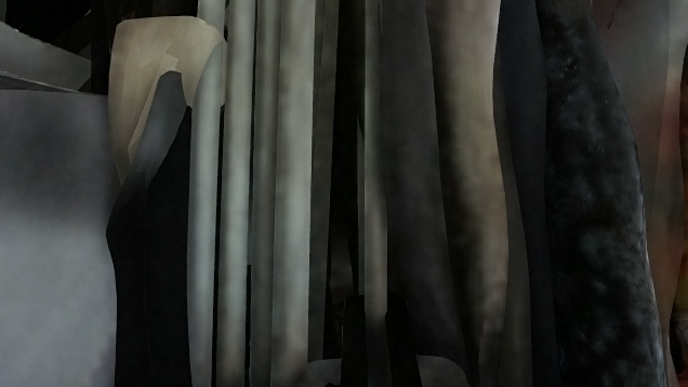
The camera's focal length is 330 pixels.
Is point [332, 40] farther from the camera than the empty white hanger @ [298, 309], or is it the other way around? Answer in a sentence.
Seen from the camera, of point [332, 40] and the empty white hanger @ [298, 309] the further one is point [332, 40].
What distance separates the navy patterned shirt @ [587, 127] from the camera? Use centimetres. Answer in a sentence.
The estimated depth of the navy patterned shirt @ [587, 127] from the camera is 7.8 cm.
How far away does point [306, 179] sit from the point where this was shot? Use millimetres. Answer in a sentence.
Looking through the camera, point [306, 179] is about 92 mm away.
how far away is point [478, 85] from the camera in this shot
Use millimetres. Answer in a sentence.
The depth of point [478, 85] is 87 mm.
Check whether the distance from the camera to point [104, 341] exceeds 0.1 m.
Nope
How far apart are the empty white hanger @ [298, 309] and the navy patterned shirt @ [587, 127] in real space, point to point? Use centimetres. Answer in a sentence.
The vector from the empty white hanger @ [298, 309] to the navy patterned shirt @ [587, 127] has a length of 8.5 cm.
